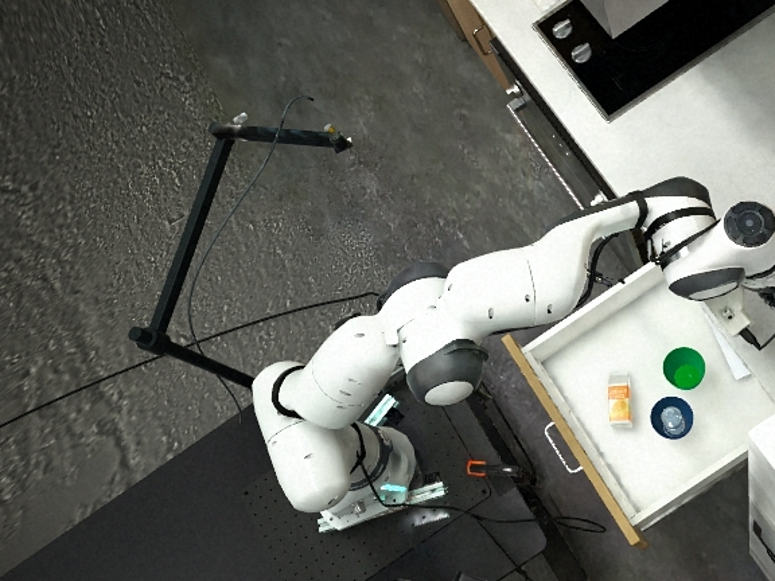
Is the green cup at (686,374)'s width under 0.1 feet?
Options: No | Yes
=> No
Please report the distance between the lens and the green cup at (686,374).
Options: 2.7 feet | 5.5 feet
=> 5.5 feet
